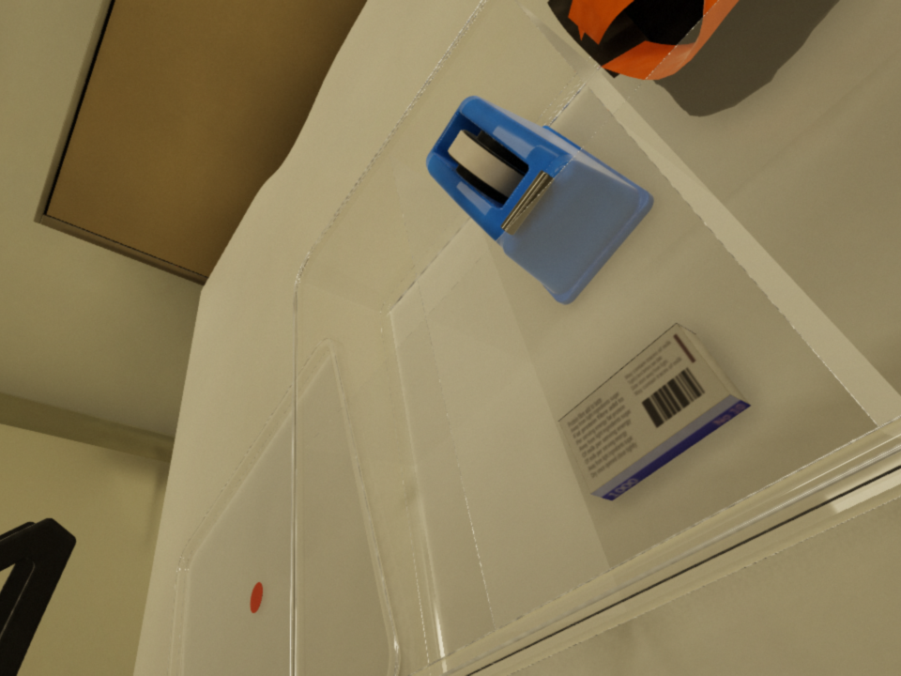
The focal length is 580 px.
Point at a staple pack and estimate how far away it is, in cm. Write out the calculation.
Pixel: (645, 410)
Edge pixels: (575, 459), (716, 362)
Span in pixels = sqrt((716 - 575)^2 + (459 - 362)^2) = 171 px
Physical span: about 5.4 cm
Depth = focal length * physical span / span in pixels = 580 * 5.4 / 171 = 18.3 cm
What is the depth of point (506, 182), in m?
0.238
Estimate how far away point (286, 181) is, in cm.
73.5
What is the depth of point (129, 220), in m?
0.911
